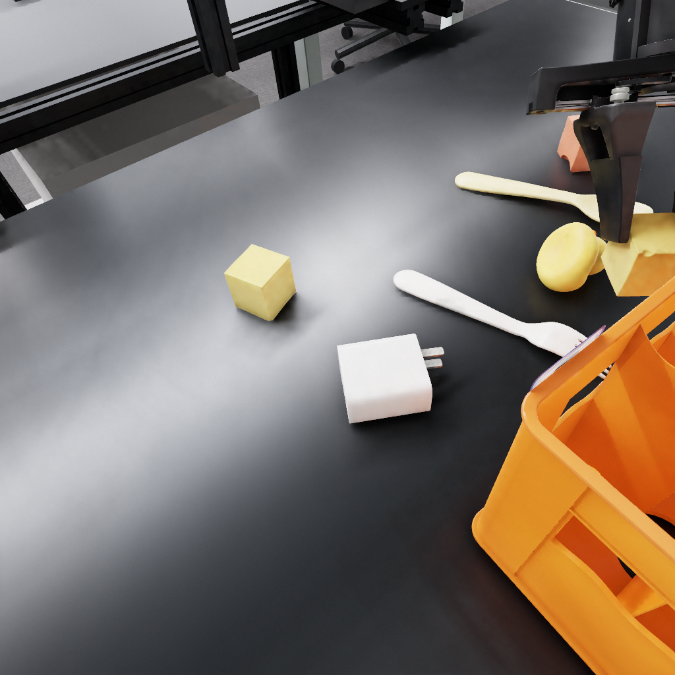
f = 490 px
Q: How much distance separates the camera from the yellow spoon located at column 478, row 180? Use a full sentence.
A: Seen from the camera, the yellow spoon located at column 478, row 180 lies at a depth of 17.1 inches.
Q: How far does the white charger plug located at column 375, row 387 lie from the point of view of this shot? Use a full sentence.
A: From the lens, the white charger plug located at column 375, row 387 is about 11.2 inches away.
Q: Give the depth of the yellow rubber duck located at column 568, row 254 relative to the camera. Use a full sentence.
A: The yellow rubber duck located at column 568, row 254 sits 13.1 inches from the camera.
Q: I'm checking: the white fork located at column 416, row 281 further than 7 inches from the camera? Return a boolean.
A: True
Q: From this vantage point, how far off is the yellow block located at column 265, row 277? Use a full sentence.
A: The distance between the lens and the yellow block located at column 265, row 277 is 13.3 inches.
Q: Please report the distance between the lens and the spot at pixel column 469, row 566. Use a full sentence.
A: The spot at pixel column 469, row 566 appears at a camera distance of 9.8 inches.
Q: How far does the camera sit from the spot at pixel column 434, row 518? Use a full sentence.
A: The camera sees the spot at pixel column 434, row 518 at a depth of 10.4 inches.
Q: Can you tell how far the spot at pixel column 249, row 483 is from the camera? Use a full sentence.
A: The distance from the camera to the spot at pixel column 249, row 483 is 11.2 inches.
